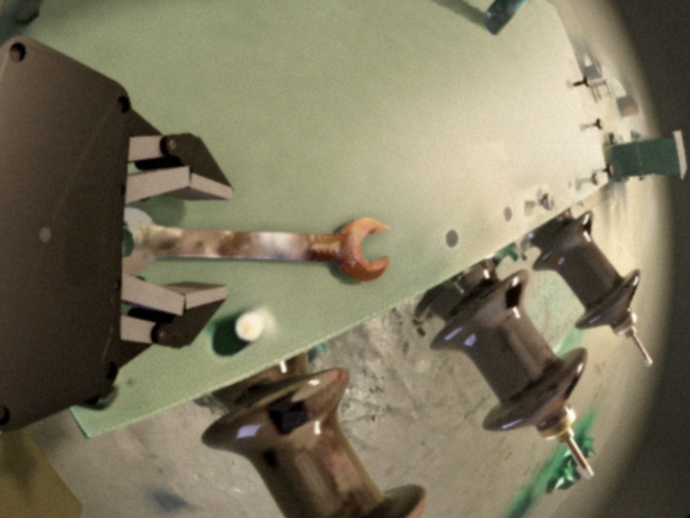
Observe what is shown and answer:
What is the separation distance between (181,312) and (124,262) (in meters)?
0.060

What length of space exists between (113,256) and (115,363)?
0.028 m

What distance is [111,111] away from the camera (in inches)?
2.39

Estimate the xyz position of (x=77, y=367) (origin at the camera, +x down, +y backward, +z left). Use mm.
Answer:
(25, -55, 61)

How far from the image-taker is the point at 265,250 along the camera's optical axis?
0.601 ft

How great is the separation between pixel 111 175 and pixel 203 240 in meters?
0.104

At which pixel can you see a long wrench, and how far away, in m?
(170, 244), 0.157 m

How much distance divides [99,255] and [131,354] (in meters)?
0.049

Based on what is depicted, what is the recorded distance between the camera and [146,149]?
0.318 ft

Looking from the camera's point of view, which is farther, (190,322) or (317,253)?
(317,253)

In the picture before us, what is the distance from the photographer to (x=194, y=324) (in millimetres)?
129

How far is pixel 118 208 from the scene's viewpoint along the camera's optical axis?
69mm

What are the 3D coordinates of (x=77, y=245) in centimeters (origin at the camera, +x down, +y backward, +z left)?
(-0.3, -5.6, 6.0)

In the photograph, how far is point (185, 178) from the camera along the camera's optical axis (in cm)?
11.6

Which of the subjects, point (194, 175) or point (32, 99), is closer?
point (32, 99)

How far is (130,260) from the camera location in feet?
0.482

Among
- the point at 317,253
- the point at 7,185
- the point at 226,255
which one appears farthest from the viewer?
the point at 317,253

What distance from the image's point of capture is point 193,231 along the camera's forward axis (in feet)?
0.537
